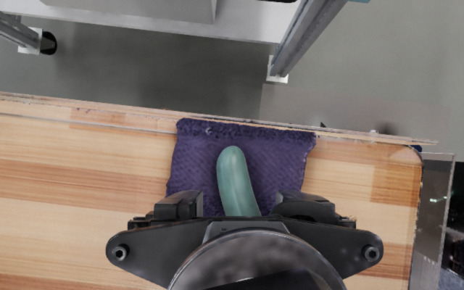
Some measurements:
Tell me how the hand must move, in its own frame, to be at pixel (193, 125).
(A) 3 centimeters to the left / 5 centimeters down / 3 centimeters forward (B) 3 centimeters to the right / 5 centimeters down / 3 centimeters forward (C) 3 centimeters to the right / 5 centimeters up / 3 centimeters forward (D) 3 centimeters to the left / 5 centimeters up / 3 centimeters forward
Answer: (D) 3 centimeters to the left / 5 centimeters up / 3 centimeters forward
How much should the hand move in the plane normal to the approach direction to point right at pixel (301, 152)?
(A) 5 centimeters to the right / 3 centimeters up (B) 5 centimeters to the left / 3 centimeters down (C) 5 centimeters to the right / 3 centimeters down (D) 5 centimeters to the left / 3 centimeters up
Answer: (A) 5 centimeters to the right / 3 centimeters up
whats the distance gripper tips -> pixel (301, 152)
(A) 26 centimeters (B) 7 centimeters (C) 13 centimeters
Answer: (B) 7 centimeters
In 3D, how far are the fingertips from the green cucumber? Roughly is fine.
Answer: 2 centimeters
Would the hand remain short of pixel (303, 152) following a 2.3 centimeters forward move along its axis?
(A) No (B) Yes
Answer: (B) Yes
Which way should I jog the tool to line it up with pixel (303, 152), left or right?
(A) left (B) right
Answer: (B) right
